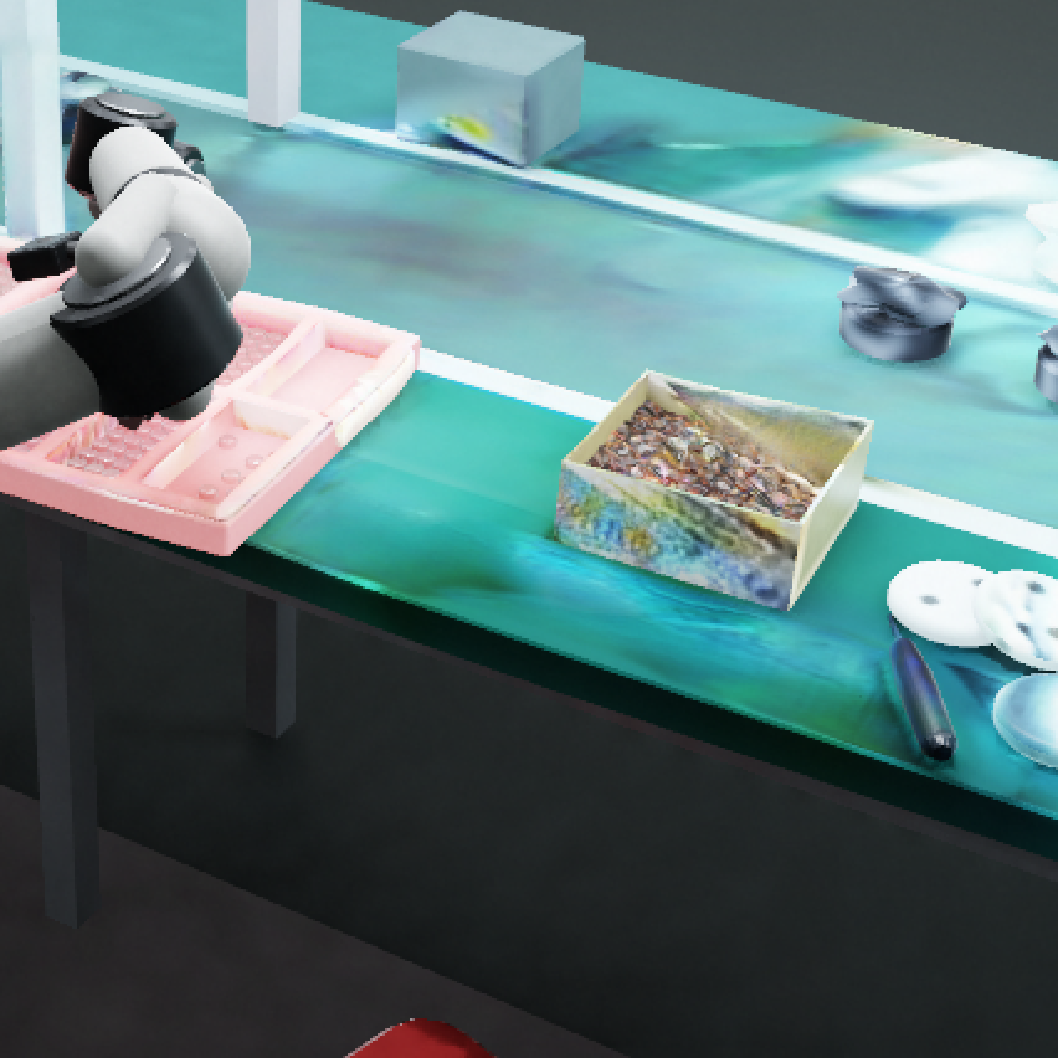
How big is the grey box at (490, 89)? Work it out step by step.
Actual span ≈ 19.0 cm
Opposite edges: (397, 70), (580, 109)
Apparent span = √((580 - 397)² + (109 - 70)²) = 187 px
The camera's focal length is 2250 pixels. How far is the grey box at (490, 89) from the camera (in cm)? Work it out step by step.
Distance = focal length · actual span / apparent span = 2250 · 19.0 / 187 = 228.6 cm
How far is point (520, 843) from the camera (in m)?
2.419
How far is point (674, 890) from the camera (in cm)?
235.7
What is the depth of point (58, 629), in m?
2.129
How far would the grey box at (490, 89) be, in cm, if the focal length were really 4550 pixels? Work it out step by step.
Distance = focal length · actual span / apparent span = 4550 · 19.0 / 187 = 462.3 cm
